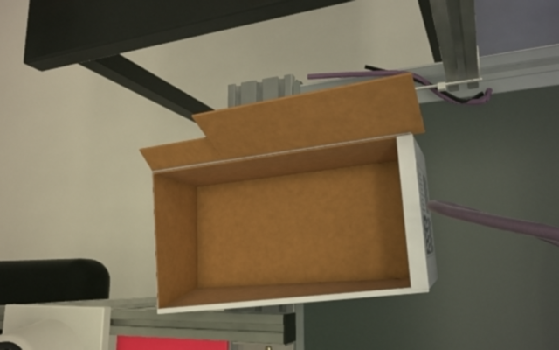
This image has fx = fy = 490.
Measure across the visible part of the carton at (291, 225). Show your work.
Actual size: about 19.4 cm
Edge pixels: (277, 98), (300, 302)
Size in the image = sqrt((300 - 277)^2 + (302 - 98)^2) = 205 px
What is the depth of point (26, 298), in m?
0.94
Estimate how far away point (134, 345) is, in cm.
61.2
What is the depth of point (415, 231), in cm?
41.6
